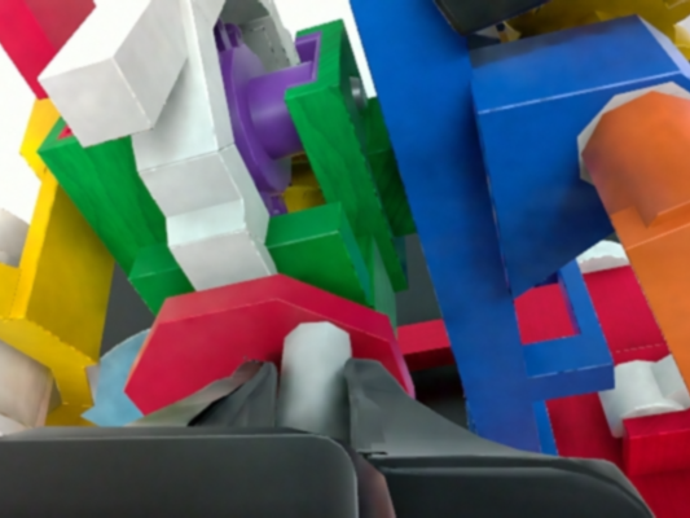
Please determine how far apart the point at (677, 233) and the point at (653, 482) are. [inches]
7 inches
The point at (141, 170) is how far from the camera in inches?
5 inches
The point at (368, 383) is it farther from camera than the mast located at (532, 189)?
No
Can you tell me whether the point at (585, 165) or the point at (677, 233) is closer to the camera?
The point at (677, 233)
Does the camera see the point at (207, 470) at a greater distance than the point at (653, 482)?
No
